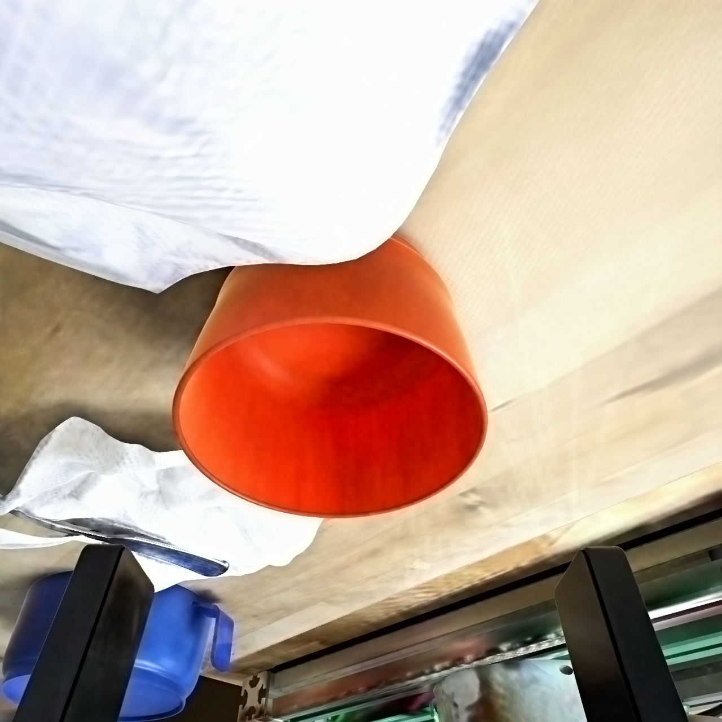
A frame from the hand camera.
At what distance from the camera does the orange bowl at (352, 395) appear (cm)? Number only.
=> 18
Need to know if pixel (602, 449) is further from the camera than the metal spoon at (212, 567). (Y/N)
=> N
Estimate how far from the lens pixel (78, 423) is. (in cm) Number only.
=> 19
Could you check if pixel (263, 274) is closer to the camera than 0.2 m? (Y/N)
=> Y
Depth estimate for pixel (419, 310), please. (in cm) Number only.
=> 11
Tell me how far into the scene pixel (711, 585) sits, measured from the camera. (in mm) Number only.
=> 313
